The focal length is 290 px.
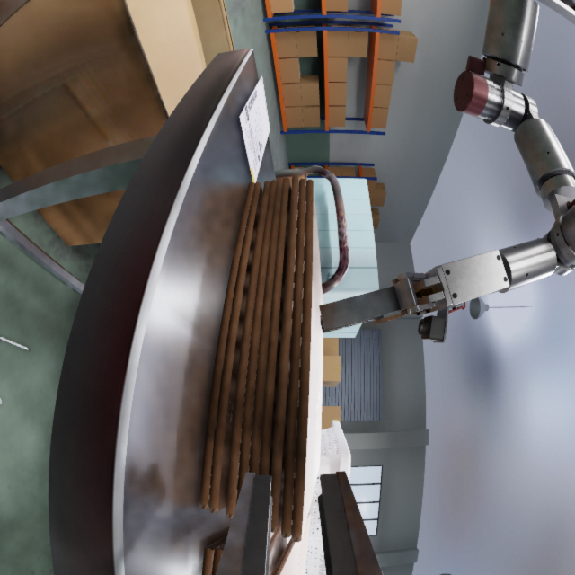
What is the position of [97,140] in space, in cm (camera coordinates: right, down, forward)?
(-38.4, -29.7, 44.4)

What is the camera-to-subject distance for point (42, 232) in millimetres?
654

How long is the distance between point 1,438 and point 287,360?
0.91m

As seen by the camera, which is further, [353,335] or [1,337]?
[353,335]

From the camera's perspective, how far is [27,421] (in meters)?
0.54

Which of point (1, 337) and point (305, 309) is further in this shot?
point (1, 337)

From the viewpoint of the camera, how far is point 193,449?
13.7cm

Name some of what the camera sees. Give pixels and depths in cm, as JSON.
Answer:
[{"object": "trolley", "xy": [338, 199], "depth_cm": 92.3}, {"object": "flat brown mailer box", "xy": [308, 364], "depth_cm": 16.5}]

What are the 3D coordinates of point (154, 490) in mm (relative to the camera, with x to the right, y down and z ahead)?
(-57, 87, 93)

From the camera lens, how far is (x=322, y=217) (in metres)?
0.99

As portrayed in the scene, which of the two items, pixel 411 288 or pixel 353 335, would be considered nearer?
pixel 411 288

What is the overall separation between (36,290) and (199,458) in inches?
34.18

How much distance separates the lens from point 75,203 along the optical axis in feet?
1.98

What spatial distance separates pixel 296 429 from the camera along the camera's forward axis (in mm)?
152

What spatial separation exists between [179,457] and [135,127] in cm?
54.1

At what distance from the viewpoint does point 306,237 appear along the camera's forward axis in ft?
0.67

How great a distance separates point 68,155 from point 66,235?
0.36 metres

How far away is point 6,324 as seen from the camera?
52.3 cm
